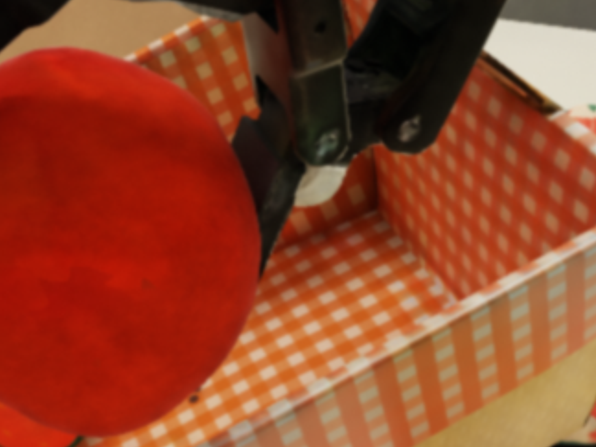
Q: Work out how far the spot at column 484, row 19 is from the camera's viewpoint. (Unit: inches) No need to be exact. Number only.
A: 10
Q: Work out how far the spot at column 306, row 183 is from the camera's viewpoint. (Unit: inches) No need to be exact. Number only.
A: 11
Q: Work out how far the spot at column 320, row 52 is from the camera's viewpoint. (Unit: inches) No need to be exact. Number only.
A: 10
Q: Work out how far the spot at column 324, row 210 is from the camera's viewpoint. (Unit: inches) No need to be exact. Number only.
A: 19
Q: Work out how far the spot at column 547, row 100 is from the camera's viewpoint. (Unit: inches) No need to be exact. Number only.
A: 14
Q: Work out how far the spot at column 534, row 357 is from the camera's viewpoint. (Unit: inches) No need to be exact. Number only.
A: 13
